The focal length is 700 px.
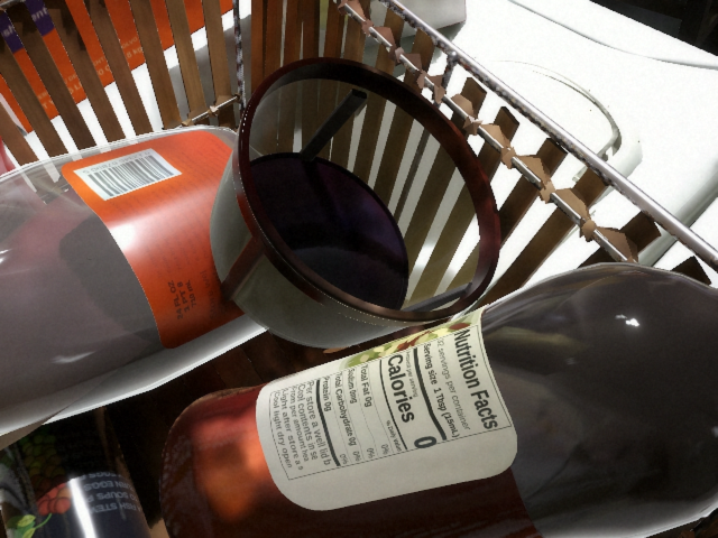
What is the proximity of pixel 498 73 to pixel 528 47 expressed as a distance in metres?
0.043

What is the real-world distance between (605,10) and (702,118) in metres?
0.199

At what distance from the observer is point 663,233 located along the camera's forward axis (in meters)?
0.323

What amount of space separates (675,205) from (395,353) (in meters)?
0.214

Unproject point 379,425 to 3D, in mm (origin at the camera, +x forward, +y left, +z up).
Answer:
(165, -5, -37)

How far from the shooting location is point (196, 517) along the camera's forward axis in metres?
0.189

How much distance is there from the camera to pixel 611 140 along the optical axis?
0.334 meters

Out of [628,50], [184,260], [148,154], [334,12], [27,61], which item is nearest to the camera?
[184,260]

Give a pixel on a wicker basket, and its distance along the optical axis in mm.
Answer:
(558, 222), 218 mm

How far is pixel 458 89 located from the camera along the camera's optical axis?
36.2cm

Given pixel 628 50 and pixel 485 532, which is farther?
pixel 628 50

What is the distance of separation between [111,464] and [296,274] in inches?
3.86

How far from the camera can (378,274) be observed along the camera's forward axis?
0.834 feet

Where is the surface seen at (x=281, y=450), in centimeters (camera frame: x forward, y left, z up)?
(17.8, 2.0, -4.6)

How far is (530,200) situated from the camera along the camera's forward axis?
224mm

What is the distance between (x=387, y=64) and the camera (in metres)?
0.263

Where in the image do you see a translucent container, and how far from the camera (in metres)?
(369,160), 0.261 metres

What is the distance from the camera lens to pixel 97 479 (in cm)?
21.7

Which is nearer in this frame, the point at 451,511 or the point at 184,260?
the point at 451,511
